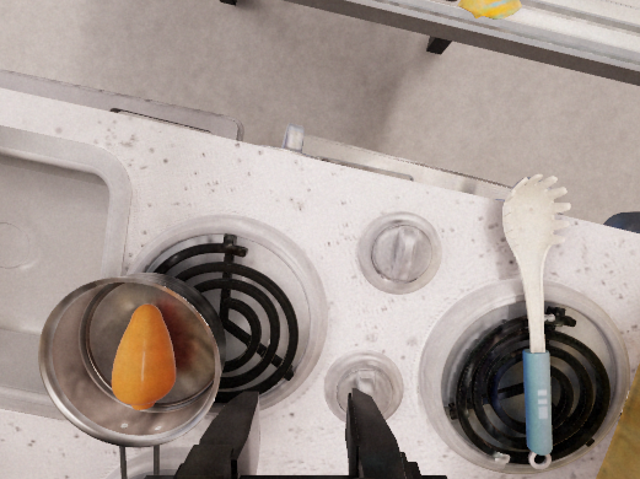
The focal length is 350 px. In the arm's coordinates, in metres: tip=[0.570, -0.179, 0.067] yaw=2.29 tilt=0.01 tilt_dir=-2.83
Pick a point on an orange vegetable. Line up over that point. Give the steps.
Orange vegetable: pixel (135, 381)
Where the gripper would land: (312, 343)
Offset right in the picture ≈ -0.090 m
Offset up in the picture ≈ -0.003 m
Picture right, in the arm's axes = (cos(yaw), sin(yaw)) = (cos(2.29), sin(2.29)) = (-0.659, 0.752)
Picture up, in the arm's axes = (-sin(yaw), cos(yaw)) = (-0.752, -0.659)
Move = offset right × picture right + offset up × picture up = -0.090 × (-0.659, 0.752) + (-0.003) × (-0.752, -0.659) = (0.062, -0.066) m
New position = tip + move = (0.570, -0.179) + (0.062, -0.066) = (0.632, -0.245) m
Distance to move = √(0.062² + (-0.066)²) = 0.091 m
Already lined up (within 0.02 m)? 0.091 ≥ 0.02, so no
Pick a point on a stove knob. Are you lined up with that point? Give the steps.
Stove knob: pixel (404, 248)
Where the gripper would land: (312, 343)
Offset right in the picture ≈ 0.055 m
Offset up in the picture ≈ 0.061 m
Picture right, in the arm's axes = (cos(yaw), sin(yaw)) = (cos(2.29), sin(2.29)) = (-0.659, 0.752)
Picture up, in the arm's axes = (-sin(yaw), cos(yaw)) = (-0.752, -0.659)
Move = offset right × picture right + offset up × picture up = 0.055 × (-0.659, 0.752) + 0.061 × (-0.752, -0.659) = (-0.082, 0.001) m
New position = tip + move = (0.570, -0.179) + (-0.082, 0.001) = (0.488, -0.178) m
Distance to move = √((-0.082)² + 0.001²) = 0.082 m
Lined up (within 0.02 m)? 0.082 ≥ 0.02, so no
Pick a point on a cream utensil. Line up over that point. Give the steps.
Cream utensil: pixel (533, 240)
Where the gripper would land: (312, 343)
Offset right in the picture ≈ 0.137 m
Offset up in the picture ≈ 0.064 m
Picture right, in the arm's axes = (cos(yaw), sin(yaw)) = (cos(2.29), sin(2.29)) = (-0.659, 0.752)
Picture up, in the arm's axes = (-sin(yaw), cos(yaw)) = (-0.752, -0.659)
Move = offset right × picture right + offset up × picture up = 0.137 × (-0.659, 0.752) + 0.064 × (-0.752, -0.659) = (-0.138, 0.061) m
New position = tip + move = (0.570, -0.179) + (-0.138, 0.061) = (0.432, -0.118) m
Distance to move = √((-0.138)² + 0.061²) = 0.151 m
Already lined up (within 0.02 m)? 0.151 ≥ 0.02, so no
